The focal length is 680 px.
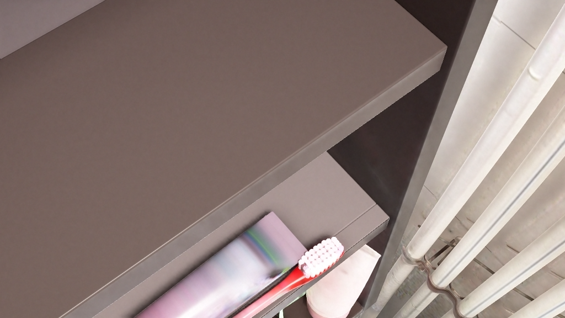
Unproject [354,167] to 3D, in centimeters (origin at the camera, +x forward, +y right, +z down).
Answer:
(41.1, 4.3, 0.5)

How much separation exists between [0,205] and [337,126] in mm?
121

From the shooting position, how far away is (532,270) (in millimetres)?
668

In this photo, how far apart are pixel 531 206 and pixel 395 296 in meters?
0.55

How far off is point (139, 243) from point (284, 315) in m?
0.36

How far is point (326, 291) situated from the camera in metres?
0.50

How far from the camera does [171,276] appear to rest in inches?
15.49

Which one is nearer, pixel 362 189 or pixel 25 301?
pixel 25 301

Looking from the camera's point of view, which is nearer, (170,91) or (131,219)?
(131,219)

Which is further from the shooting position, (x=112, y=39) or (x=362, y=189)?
(x=362, y=189)

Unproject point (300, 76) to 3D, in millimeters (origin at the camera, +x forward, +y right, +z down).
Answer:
(259, 7, -31)

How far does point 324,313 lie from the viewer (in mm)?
533

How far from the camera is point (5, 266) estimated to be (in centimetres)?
22.3

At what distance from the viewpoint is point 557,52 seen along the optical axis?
0.48 meters

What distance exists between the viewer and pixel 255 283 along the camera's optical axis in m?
0.37

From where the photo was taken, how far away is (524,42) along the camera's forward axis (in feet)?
1.90

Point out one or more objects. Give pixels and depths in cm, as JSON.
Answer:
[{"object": "toothpaste tube", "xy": [252, 252], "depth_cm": 37.6}, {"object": "red toothbrush", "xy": [319, 263], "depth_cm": 38.0}]

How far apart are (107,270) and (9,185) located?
0.160ft
